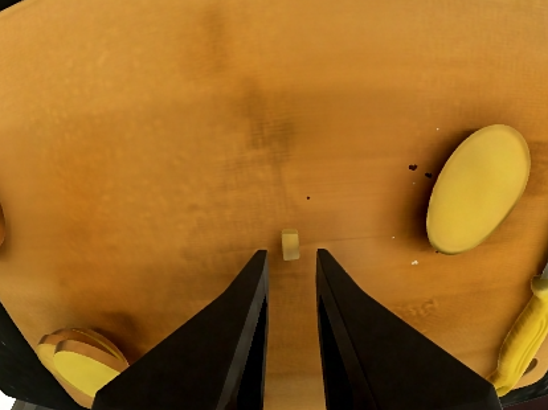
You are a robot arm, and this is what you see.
estimated 3D distance, the spot at (x=328, y=218) to the knife at (x=524, y=349) (mm):
130
depth reading for the knife at (x=524, y=349) (mm):
141
the spot at (x=469, y=311) → the spot at (x=154, y=20) length (mm):
170
depth at the spot at (x=266, y=205) (mm):
121
the spot at (x=469, y=311) depth estimate (mm):
143
estimated depth of the spot at (x=148, y=298) (mm):
146
